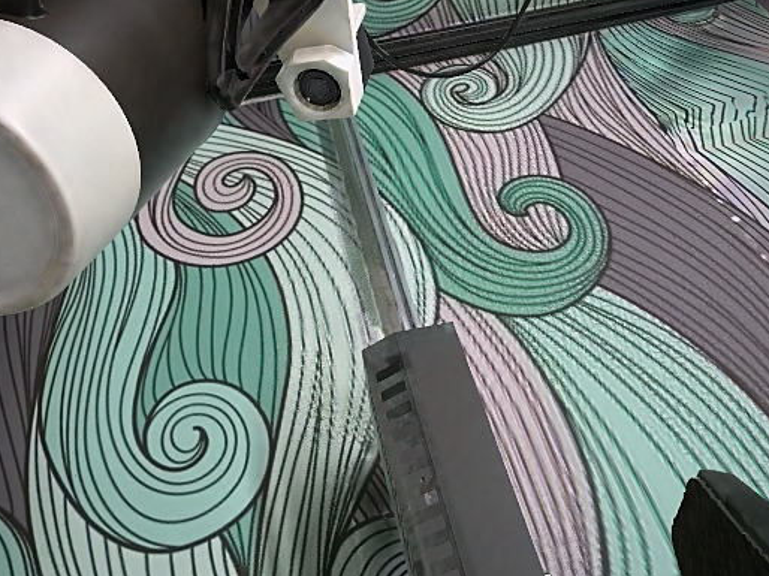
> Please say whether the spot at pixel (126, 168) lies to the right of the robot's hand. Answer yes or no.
No
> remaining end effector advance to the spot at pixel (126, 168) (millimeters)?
About 110 mm.
